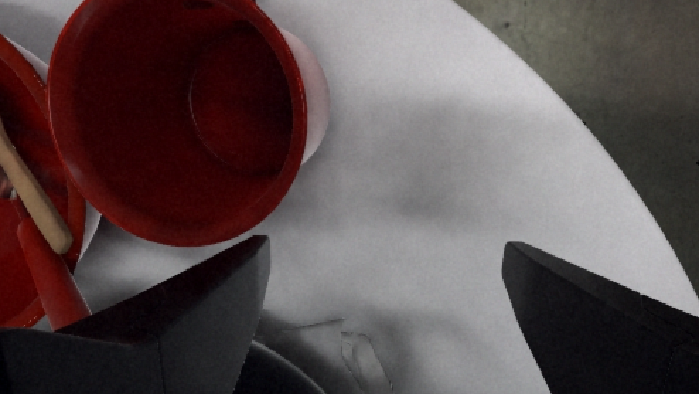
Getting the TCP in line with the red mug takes 0.09 m to the left and 0.03 m up.
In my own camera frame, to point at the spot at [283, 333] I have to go down.
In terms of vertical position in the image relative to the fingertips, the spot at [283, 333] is further down.
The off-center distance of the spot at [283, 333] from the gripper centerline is 0.05 m to the left.
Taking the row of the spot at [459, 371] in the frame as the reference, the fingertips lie above it.
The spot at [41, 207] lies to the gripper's left.
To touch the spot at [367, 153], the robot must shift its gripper 0.00 m to the left, 0.00 m up and 0.10 m forward.
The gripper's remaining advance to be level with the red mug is 0.12 m.
